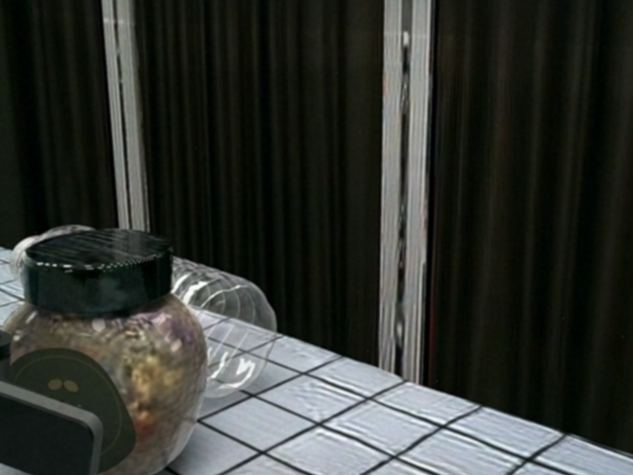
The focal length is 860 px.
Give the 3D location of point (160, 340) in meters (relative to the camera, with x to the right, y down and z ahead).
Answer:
(-0.064, 0.042, 0.353)

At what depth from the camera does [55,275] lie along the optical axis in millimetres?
343

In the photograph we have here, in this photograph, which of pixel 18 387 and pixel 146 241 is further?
pixel 146 241

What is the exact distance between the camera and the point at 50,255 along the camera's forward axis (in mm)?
357

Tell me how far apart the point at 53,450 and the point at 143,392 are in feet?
0.33

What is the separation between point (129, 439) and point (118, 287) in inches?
2.44

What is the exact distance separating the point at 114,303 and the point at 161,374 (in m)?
0.04

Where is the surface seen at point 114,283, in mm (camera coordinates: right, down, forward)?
(-81, 19, 345)

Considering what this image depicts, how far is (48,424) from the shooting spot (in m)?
0.24

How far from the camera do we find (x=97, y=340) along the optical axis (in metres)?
0.34

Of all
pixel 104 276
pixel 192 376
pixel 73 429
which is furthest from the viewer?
pixel 192 376

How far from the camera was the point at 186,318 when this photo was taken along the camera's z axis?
0.37 meters

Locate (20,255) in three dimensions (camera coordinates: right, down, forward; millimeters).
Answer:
(-196, 12, 574)

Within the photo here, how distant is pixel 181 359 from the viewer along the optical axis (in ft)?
1.18

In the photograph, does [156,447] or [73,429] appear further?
[156,447]

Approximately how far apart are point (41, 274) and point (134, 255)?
3.7cm

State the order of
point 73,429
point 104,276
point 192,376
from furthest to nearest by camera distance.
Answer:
point 192,376 > point 104,276 > point 73,429

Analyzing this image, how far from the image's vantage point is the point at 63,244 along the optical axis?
374 mm

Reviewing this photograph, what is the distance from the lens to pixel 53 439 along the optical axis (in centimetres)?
24.4

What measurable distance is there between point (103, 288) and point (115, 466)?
0.247 feet

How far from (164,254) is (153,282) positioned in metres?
0.01

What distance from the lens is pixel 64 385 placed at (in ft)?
1.15
